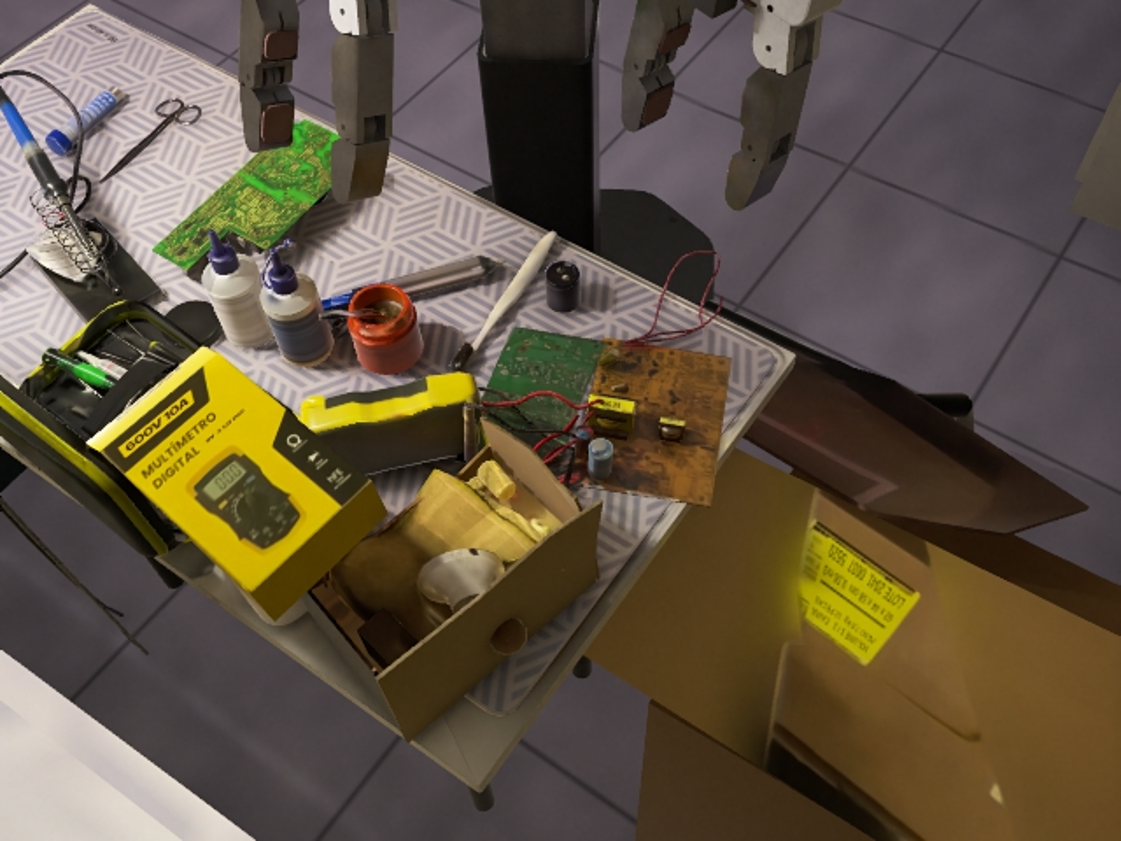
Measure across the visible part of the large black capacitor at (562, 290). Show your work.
Actual span: about 5.0 cm
Edges: (562, 261), (562, 313)
Apparent span = 313 - 261 = 52 px
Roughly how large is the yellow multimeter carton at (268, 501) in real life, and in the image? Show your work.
Actual span: about 19.0 cm
Edges: (149, 392), (336, 563)
Apparent span = sqrt((336 - 149)^2 + (563 - 392)^2) = 253 px
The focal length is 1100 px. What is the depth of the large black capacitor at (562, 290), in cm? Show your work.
Distance = focal length * actual span / apparent span = 1100 * 5.0 / 52 = 105.8 cm
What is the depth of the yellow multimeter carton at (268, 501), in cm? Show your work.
Distance = focal length * actual span / apparent span = 1100 * 19.0 / 253 = 82.6 cm
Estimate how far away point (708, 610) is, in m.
1.040
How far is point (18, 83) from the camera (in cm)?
130.0
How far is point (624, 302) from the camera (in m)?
1.081
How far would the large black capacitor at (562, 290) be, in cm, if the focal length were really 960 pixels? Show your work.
Distance = focal length * actual span / apparent span = 960 * 5.0 / 52 = 92.3 cm
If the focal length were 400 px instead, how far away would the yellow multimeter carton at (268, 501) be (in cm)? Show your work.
Distance = focal length * actual span / apparent span = 400 * 19.0 / 253 = 30.0 cm
